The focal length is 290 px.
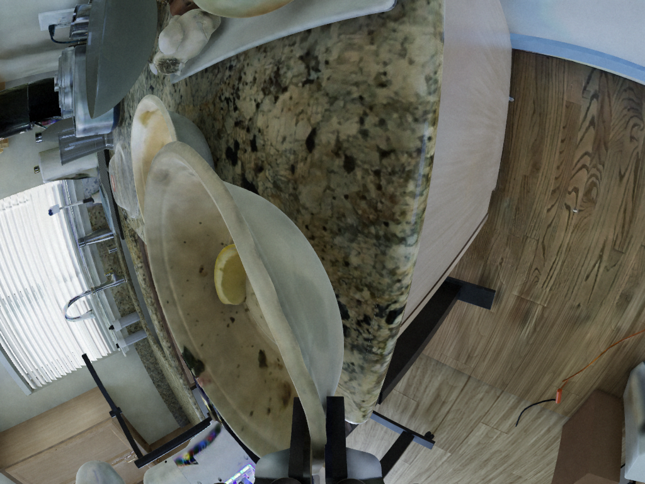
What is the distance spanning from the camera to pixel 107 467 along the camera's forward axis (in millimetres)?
342

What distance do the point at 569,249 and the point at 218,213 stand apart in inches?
42.44

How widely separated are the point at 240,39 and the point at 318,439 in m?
0.244

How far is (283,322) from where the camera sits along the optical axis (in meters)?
0.078

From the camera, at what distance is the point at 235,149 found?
0.256 metres

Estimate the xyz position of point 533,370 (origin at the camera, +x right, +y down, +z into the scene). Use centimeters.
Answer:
(91.1, 55.4, 92.0)

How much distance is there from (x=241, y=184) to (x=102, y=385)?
3.386ft

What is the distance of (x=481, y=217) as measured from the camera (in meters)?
0.729

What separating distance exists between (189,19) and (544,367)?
1.462m

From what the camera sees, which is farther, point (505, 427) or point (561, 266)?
point (505, 427)

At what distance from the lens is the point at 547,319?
0.847m

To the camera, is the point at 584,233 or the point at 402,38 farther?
the point at 584,233

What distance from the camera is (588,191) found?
2.107 feet

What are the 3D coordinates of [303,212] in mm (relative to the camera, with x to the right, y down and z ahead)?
(-15, -23, 221)

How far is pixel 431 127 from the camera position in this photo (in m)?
0.145

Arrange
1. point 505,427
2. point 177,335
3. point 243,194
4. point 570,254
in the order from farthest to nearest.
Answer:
point 505,427
point 570,254
point 177,335
point 243,194

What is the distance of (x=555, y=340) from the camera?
83.3cm

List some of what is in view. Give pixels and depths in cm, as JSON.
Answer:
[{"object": "white garlic bulb", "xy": [174, 52], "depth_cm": 19.9}, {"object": "clear plastic lid", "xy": [116, 176], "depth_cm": 57.6}, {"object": "dark grey bowl", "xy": [116, 36], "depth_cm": 22.3}]
